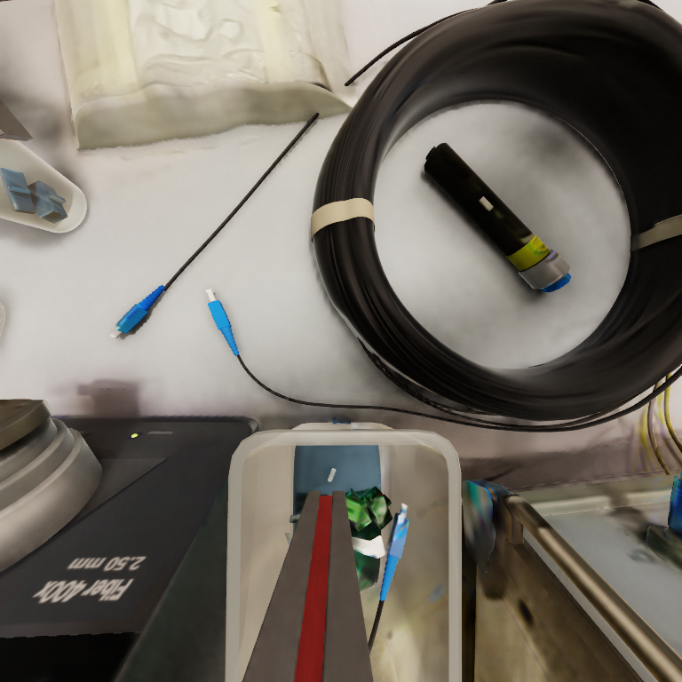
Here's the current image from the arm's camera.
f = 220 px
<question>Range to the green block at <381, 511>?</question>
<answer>17.1 cm</answer>
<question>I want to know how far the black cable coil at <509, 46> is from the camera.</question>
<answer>16.1 cm</answer>
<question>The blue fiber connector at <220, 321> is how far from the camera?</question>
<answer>17.8 cm</answer>
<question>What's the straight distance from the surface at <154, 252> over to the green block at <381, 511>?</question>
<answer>28.2 cm</answer>
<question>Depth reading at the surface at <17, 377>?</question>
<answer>18.1 cm</answer>
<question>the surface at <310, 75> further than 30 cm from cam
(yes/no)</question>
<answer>no</answer>
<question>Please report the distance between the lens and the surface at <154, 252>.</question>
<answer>18.7 cm</answer>
